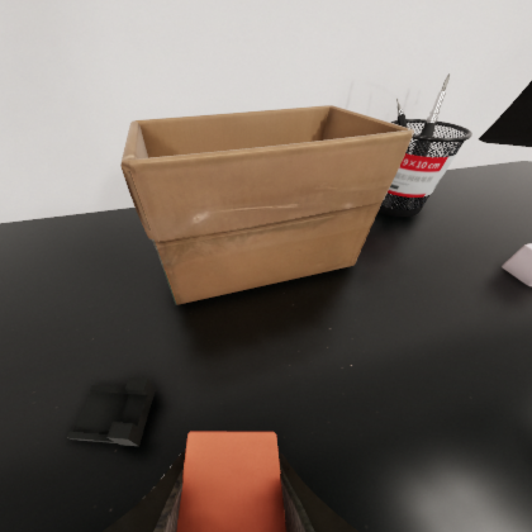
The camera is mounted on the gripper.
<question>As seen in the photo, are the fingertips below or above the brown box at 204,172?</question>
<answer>below</answer>
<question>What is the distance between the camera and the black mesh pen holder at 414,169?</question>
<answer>roughly 0.291 m</answer>
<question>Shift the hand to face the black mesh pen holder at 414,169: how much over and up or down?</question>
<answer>0.223 m right and 0.236 m up</answer>
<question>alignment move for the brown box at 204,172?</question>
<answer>0.017 m left and 0.146 m up</answer>
